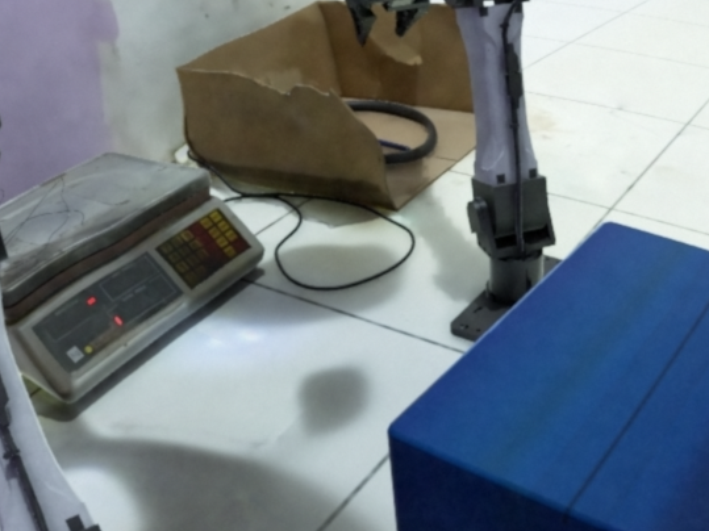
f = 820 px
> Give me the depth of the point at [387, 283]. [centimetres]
101.8 centimeters
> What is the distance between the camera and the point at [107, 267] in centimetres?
92.9 centimeters
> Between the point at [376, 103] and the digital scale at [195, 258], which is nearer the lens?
the digital scale at [195, 258]
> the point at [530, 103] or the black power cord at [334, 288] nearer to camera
the black power cord at [334, 288]
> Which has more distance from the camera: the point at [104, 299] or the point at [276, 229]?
the point at [276, 229]
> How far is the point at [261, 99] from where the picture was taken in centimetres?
118.2 centimeters
